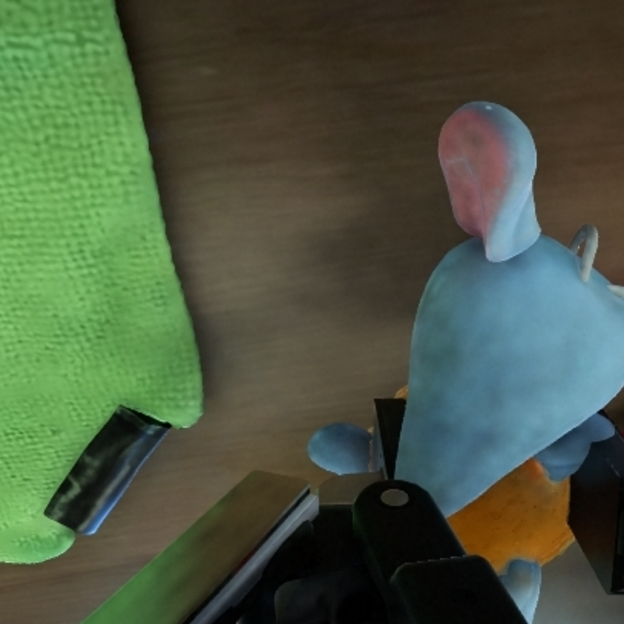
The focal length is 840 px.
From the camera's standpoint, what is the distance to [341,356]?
0.20 meters

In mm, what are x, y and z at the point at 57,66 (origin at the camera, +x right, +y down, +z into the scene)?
(-43, -41, 142)

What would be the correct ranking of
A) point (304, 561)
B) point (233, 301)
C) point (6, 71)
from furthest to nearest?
point (233, 301) > point (6, 71) > point (304, 561)

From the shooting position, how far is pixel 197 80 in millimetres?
150

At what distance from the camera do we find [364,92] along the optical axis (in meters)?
0.15

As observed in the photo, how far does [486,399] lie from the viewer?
0.13 metres

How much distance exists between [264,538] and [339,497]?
28mm

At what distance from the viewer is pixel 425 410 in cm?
13.6

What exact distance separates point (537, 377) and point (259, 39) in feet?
0.24

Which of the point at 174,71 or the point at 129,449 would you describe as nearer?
the point at 174,71

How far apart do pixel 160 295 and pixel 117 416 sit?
39mm

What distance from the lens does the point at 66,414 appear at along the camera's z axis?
0.20 metres

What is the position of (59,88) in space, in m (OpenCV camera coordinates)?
(-0.044, -0.039, 0.145)

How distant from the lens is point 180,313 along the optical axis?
18.2 cm

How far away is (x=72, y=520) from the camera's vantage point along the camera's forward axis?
0.22 meters

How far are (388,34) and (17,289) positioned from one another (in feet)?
0.29

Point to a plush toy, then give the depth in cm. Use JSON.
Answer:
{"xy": [538, 328], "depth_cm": 13.0}

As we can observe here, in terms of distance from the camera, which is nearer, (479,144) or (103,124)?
(479,144)
